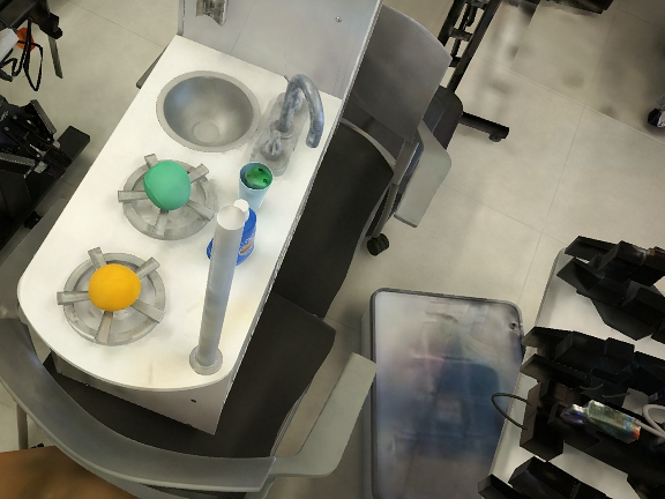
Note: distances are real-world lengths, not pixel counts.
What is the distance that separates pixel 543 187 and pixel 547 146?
0.597 ft

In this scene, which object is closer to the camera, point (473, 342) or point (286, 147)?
point (286, 147)

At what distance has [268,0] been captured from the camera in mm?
1080

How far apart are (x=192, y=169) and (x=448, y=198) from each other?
1.348 m

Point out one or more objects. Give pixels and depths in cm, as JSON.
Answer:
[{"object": "yellow ovoid", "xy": [110, 285], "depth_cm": 87.6}, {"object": "light blue cup", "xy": [249, 195], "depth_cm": 101.0}, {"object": "sink basin", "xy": [215, 103], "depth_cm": 118.8}, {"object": "tap spout", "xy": [288, 104], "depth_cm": 105.6}, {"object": "green ball", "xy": [167, 177], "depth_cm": 96.8}]

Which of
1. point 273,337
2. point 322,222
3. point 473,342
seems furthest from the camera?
point 473,342

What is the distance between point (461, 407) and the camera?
5.865 feet

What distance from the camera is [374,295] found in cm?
187.8

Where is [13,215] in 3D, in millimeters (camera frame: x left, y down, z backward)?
(818, -87, -1803)

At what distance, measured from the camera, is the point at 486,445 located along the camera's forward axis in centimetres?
175.4

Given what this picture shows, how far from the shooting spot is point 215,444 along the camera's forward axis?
4.278 feet

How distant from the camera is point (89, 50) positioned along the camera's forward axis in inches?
88.82

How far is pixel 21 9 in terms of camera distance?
1322mm

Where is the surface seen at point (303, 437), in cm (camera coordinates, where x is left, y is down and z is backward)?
(7.4, 47.0, -180.1)

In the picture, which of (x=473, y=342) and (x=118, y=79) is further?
(x=118, y=79)

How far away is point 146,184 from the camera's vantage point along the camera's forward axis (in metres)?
0.974

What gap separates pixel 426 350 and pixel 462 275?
1.243ft

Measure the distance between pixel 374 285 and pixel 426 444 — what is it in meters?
0.504
